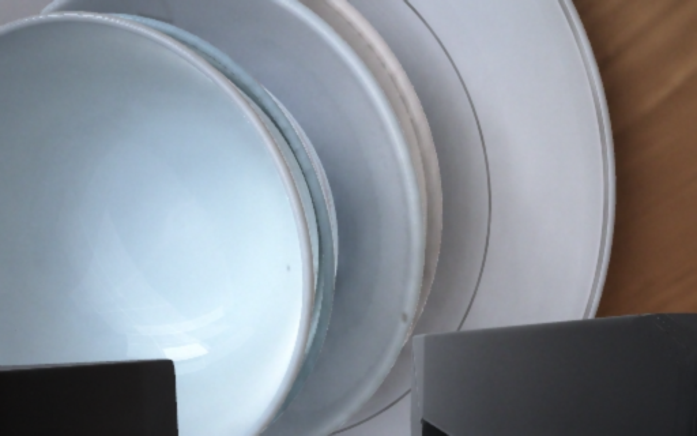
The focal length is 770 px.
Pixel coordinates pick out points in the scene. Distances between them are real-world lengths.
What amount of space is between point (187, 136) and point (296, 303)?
2.26 inches

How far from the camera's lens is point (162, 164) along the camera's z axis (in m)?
0.225

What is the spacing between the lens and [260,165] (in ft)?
0.694

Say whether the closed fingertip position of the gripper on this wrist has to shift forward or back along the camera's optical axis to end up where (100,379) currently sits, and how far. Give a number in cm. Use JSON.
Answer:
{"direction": "back", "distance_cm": 3.1}

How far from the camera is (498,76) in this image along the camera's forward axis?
8.79 inches

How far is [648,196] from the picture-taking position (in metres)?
0.236

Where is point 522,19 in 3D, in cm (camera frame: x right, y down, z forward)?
(4.9, -5.5, 21.5)

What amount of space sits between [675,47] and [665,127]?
2.4 cm

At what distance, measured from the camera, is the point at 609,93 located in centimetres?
23.4

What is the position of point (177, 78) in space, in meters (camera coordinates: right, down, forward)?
(-0.045, -0.037, 0.205)

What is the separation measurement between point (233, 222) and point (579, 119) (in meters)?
0.102

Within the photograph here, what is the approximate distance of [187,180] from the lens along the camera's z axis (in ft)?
0.735

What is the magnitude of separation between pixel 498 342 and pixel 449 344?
0.018 meters

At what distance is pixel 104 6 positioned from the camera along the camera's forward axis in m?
0.223

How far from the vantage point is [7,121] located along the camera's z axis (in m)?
0.209

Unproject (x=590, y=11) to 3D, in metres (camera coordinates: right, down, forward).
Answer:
(0.073, -0.062, 0.231)

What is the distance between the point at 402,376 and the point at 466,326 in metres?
0.029

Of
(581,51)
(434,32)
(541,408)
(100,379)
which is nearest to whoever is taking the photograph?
(541,408)

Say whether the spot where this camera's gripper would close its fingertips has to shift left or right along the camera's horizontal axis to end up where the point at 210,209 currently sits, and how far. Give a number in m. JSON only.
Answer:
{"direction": "left", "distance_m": 0.033}

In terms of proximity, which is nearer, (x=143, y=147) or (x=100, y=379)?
(x=100, y=379)

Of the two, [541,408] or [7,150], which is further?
[7,150]

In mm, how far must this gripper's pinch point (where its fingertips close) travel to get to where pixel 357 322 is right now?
124

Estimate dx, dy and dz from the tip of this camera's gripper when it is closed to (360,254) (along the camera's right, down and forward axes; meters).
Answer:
(0.011, -0.013, 0.126)

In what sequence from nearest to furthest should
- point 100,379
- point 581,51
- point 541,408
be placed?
point 541,408 < point 100,379 < point 581,51

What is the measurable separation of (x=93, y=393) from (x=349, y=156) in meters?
0.159

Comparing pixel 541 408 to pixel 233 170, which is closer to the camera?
pixel 541 408

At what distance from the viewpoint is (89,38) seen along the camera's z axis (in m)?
0.183
